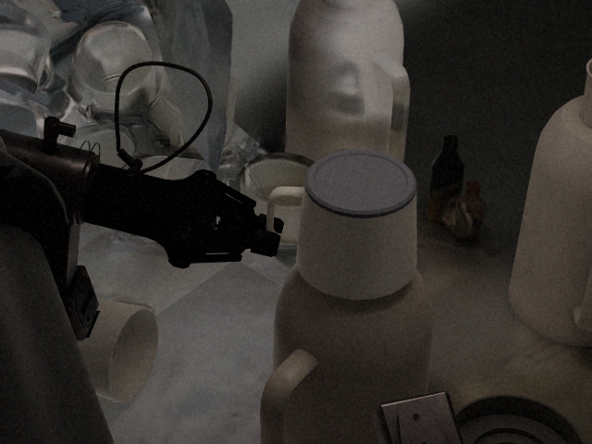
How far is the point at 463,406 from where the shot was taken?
3.581 feet

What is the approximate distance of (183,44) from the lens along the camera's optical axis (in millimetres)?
1282

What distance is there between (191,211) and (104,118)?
536 mm

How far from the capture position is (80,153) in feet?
2.92

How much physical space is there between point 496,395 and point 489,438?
0.131 ft

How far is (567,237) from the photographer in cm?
112.3

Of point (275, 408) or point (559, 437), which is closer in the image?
point (275, 408)

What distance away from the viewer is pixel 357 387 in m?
0.90

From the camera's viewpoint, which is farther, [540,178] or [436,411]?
[540,178]

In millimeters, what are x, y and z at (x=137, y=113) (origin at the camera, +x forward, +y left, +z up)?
(1418, 187, 128)

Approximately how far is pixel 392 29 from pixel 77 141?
367 mm

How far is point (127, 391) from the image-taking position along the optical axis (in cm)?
113.1

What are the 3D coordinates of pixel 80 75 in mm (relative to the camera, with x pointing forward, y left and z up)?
(1372, 245, 167)

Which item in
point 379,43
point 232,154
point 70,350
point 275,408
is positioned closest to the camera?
point 70,350

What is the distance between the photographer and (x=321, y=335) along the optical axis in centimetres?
88.9

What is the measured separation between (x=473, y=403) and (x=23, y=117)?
1.848ft

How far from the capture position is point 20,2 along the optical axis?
52.93 inches
